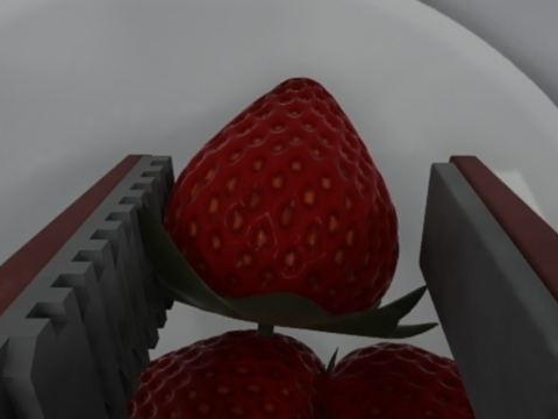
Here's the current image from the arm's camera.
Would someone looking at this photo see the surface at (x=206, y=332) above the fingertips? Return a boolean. False.
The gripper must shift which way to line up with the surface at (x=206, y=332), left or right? Left.
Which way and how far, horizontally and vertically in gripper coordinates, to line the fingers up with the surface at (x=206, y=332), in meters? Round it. Left by 0.02 m, down by 0.03 m.
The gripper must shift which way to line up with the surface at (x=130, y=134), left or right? Left.
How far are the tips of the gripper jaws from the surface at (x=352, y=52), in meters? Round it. 0.03 m.
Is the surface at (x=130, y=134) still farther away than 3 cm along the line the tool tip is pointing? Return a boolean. False
